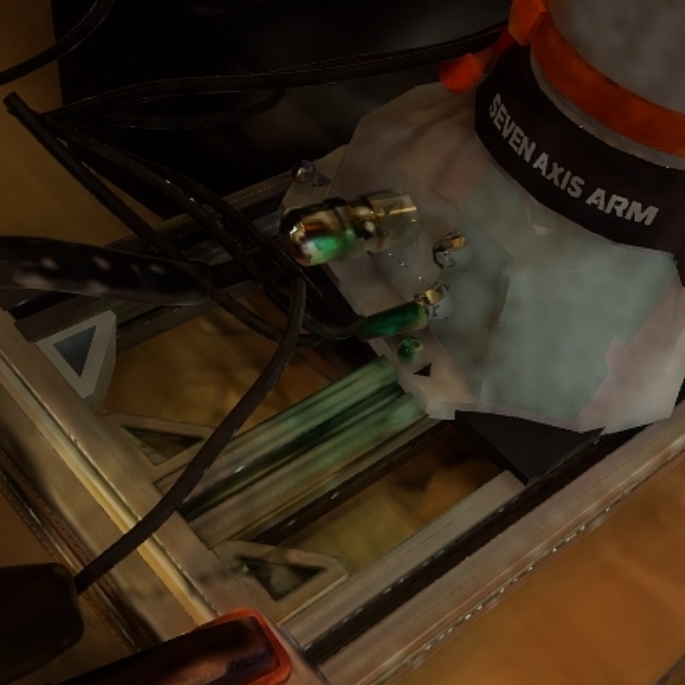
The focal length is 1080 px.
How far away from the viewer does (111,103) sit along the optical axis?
45.3cm

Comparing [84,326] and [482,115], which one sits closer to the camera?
[482,115]

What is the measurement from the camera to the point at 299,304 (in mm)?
422

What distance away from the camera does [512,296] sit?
0.433 metres

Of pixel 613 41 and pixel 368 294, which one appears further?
pixel 368 294

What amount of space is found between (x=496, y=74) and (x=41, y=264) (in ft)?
0.648

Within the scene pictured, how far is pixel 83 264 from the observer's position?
1.342 feet

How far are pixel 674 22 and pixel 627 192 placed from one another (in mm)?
65

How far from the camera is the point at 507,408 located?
47.3 cm

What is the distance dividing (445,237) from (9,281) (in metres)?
0.178

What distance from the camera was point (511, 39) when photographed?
44.1cm

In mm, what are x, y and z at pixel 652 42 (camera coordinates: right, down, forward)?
(104, -101, 365)

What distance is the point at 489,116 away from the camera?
1.432 ft

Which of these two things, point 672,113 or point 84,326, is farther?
point 84,326

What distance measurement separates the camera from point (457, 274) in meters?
0.466

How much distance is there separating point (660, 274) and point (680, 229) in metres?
0.026

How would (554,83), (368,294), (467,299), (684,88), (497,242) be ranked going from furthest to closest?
(368,294) > (467,299) > (497,242) > (554,83) > (684,88)

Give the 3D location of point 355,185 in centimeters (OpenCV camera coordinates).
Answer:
(0.6, -7.5, 52.0)

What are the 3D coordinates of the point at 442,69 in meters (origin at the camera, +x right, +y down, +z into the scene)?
(0.042, -0.113, 0.451)

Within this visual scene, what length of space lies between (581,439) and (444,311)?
8.3 centimetres

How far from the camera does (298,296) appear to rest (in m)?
0.428

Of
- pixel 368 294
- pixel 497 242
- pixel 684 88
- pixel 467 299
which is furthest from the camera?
pixel 368 294

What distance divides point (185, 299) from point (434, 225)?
11.3cm
